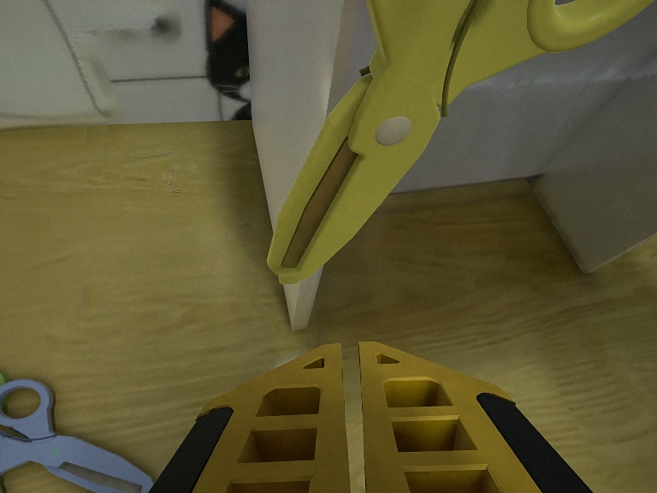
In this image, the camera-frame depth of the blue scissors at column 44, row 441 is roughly 243 millimetres.
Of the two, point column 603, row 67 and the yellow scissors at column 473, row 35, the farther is point column 603, row 67.
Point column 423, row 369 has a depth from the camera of 74 millimetres.
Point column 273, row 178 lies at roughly 284 millimetres from the camera.
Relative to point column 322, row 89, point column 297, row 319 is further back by 177 millimetres.
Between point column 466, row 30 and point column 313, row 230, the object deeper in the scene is point column 313, row 230.
